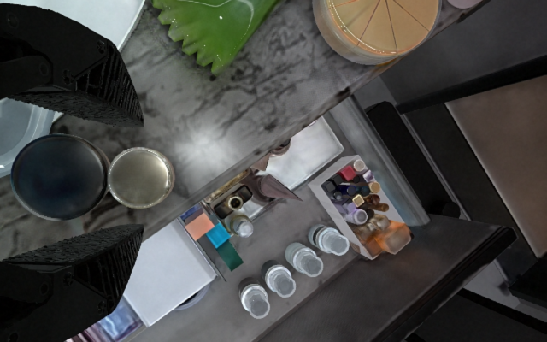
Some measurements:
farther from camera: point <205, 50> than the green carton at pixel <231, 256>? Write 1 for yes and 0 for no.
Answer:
0
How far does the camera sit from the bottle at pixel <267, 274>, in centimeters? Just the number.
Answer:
59.7
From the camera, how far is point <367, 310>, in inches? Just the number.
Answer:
21.2
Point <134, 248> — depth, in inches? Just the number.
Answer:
6.8
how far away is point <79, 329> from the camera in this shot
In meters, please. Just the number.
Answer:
0.128
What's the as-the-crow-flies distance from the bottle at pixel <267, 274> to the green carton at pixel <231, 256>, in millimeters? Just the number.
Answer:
101
